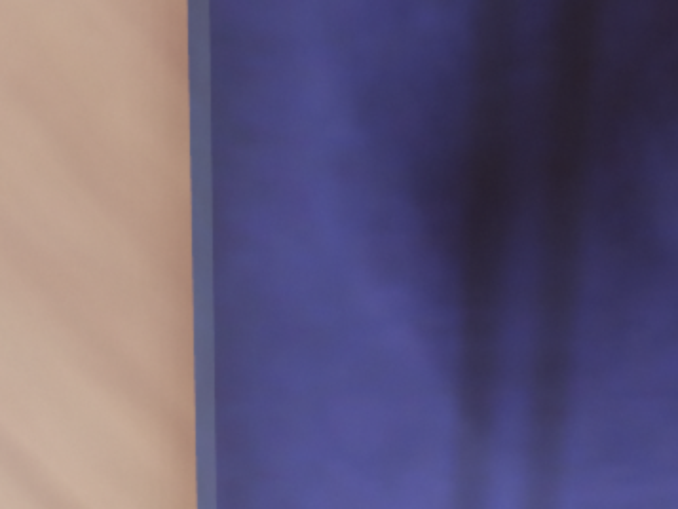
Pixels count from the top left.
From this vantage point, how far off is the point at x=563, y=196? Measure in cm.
about 9.9 cm
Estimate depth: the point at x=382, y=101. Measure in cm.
about 9.7 cm
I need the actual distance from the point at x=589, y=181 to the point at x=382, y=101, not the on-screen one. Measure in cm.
about 1.1 cm
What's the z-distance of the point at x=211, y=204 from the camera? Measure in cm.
about 9.9 cm
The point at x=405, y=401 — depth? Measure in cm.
about 10.4 cm
